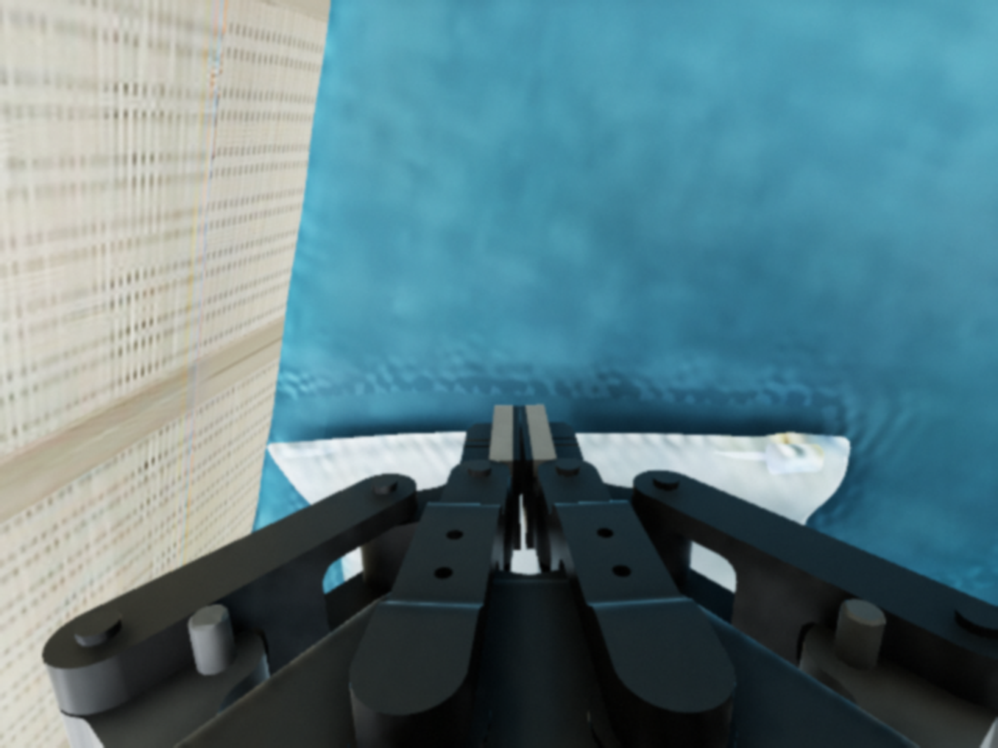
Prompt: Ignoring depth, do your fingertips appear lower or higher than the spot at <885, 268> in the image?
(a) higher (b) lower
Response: b

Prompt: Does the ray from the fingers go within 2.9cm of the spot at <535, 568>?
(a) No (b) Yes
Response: a

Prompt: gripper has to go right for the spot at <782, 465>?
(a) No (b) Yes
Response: b

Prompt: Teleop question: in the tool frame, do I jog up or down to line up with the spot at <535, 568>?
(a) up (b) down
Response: b

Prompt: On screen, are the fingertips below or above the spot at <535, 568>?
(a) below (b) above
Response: b

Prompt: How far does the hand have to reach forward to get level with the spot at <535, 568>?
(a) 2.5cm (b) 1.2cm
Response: a

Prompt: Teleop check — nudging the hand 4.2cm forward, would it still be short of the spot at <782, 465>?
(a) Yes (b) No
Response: b

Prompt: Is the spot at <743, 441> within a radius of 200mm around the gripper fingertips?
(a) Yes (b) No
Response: a

